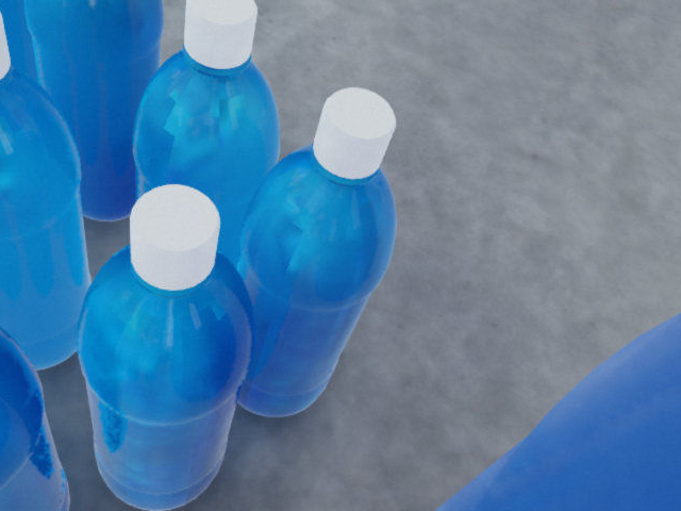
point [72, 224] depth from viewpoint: 14.9 inches
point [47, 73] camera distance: 17.0 inches
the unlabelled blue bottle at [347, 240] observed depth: 13.0 inches
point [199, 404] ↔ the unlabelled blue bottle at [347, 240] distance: 3.7 inches
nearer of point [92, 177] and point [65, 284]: point [65, 284]
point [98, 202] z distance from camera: 20.5 inches
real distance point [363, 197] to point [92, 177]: 9.8 inches
